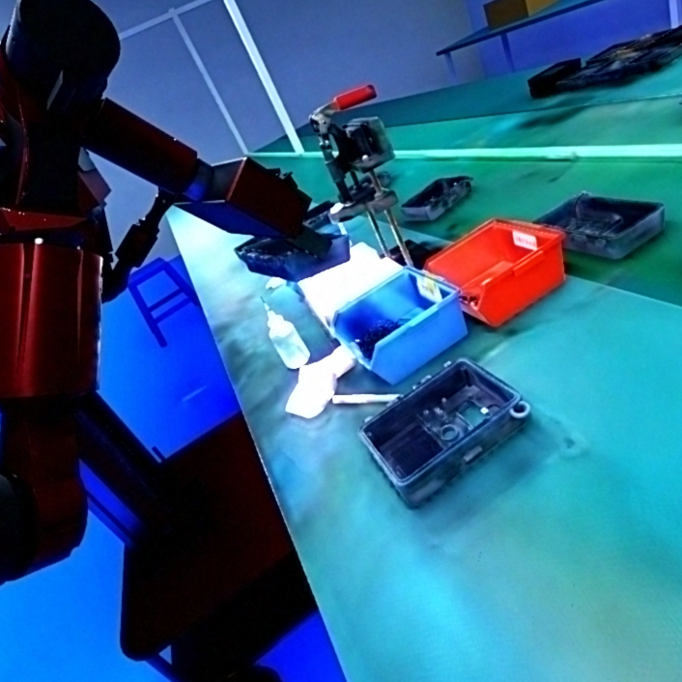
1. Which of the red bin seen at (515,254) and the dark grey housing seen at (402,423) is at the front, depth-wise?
The closer one is the dark grey housing.
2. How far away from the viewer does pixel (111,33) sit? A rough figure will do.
Its depth is about 29 cm.
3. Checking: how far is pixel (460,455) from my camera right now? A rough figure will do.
40 cm from the camera.
